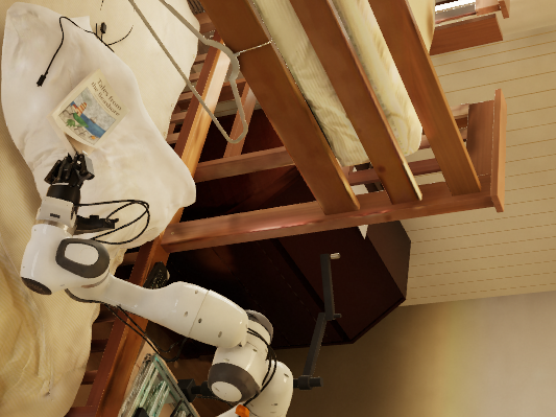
Quick one: is the book at column 94, row 120 under 0.6 ft wide?
a: No
b: Yes
Answer: b: Yes
Could you estimate how far the book at column 94, row 120 is from the camera?
a: 6.9 ft
b: 23.9 ft
c: 44.6 ft
d: 12.9 ft
Answer: a: 6.9 ft
Estimate the true distance between the book at column 94, row 120 and the clothes hanger at column 218, row 46.
a: 1.2 ft
b: 3.8 ft
c: 0.7 ft
d: 2.2 ft
Answer: a: 1.2 ft
Please report the distance between the lens and the clothes hanger.
a: 11.6 ft
b: 21.1 ft
c: 3.5 ft
d: 6.3 ft
Answer: d: 6.3 ft
